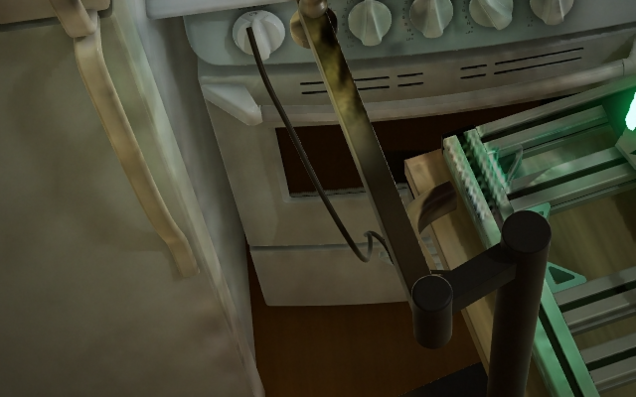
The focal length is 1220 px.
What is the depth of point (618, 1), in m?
1.435
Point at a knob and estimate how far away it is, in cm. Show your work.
Pixel: (370, 28)
Edges: (350, 10), (386, 32)
Span in the image = √((386 − 350)² + (32 − 10)²) = 42 px
Actual span ≈ 5.1 cm
Depth = focal length × actual span / span in the image = 1220 × 5.1 / 42 = 148.1 cm
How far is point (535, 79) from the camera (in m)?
1.487
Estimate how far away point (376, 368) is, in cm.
214.1
